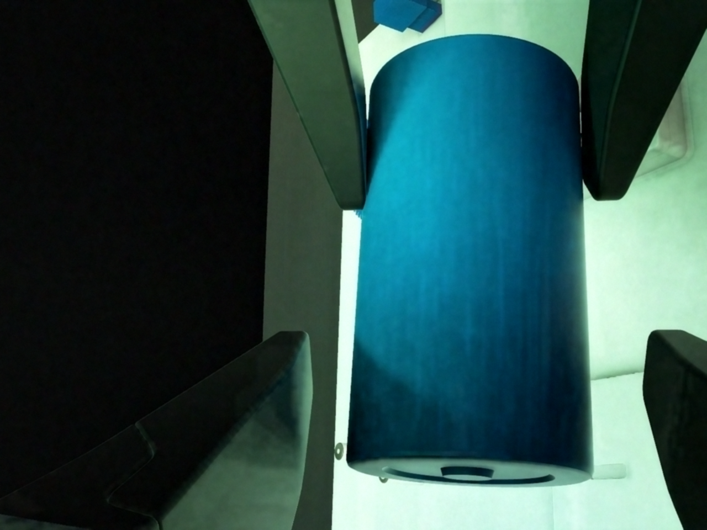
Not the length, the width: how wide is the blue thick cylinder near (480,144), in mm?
Around 31 mm
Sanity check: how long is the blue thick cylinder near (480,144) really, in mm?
Around 61 mm
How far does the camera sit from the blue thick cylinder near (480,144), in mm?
Around 106 mm
